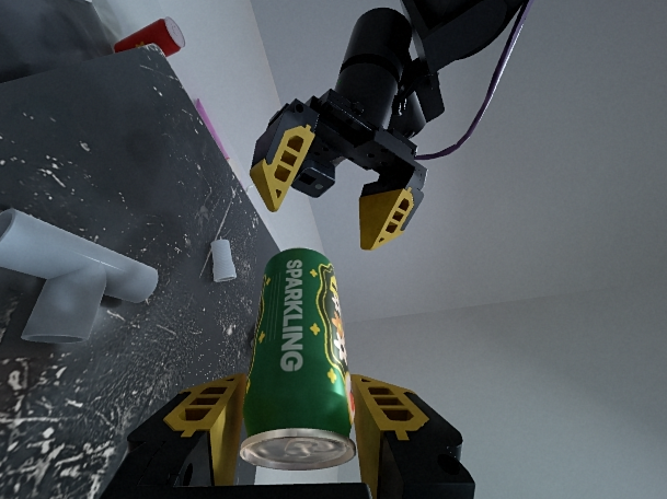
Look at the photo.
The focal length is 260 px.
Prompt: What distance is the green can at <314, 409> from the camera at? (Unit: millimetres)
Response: 115

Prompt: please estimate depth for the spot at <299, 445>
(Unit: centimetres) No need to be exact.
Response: 12

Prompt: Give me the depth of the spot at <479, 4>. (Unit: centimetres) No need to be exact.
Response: 19

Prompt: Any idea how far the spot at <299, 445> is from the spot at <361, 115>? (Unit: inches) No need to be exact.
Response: 9

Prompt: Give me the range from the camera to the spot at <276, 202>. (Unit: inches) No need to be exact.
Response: 7

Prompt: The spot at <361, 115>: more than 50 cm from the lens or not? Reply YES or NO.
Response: NO

